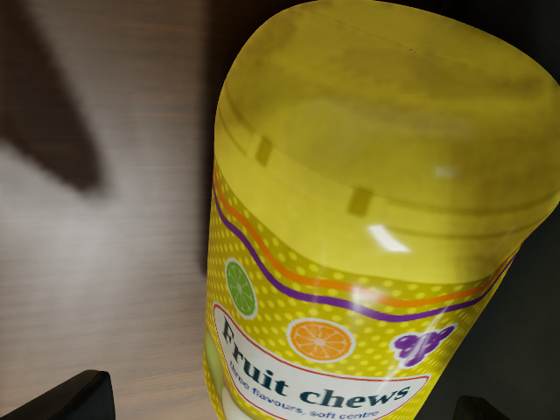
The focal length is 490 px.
Q1. Please tell me the depth of the surface at (244, 345) as seen from the camera. (in millimeters)
A1. 88

Q2. Which is at a greater distance from the camera, the surface at (292, 199) or the surface at (89, 12)?
A2. surface at (89, 12)

Q3. Say the depth of the surface at (172, 273). (in millimeters)
A3. 132

Q4. Give me the range from the camera to the surface at (10, 195). (in millimeters)
A4. 101

Q5. How far away does the surface at (43, 133) sit from the point where this was shot (millimeters)?
A5. 95

Q6. I'd like the distance from the camera to the surface at (525, 346). (in millimeters)
A6. 107

